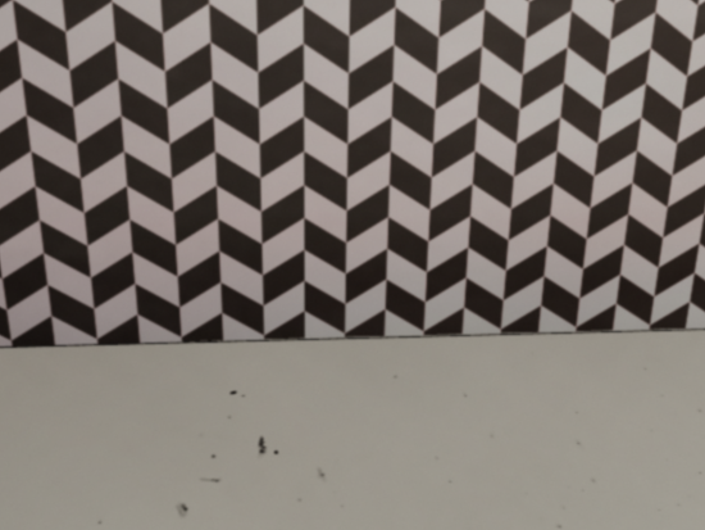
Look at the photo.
Question: Need depth of the spot at pixel x=519, y=21 from the camera. Answer in metres.
Answer: Looks like 0.439 metres.

Question: Need depth of the spot at pixel x=350, y=395 from the camera. Answer in metres.
Answer: Looks like 0.399 metres.

Question: Need depth of the spot at pixel x=565, y=416 from the camera. Answer in metres.
Answer: Looks like 0.384 metres.

Question: Need depth of the spot at pixel x=196, y=21 from the camera. Answer in metres.
Answer: Looks like 0.425 metres.

